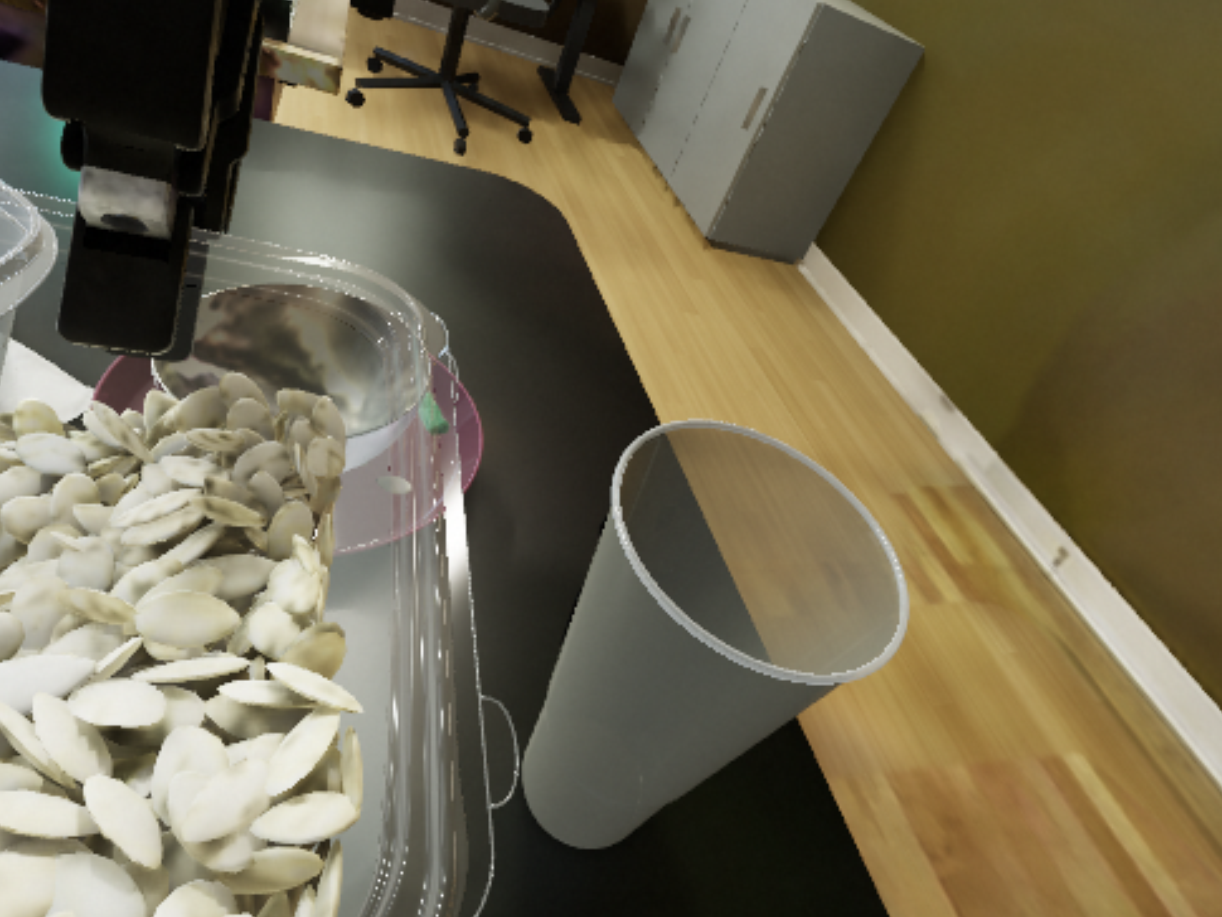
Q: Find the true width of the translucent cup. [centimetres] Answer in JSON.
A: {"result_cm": 8.2}
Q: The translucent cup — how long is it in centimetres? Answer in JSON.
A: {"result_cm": 13.2}
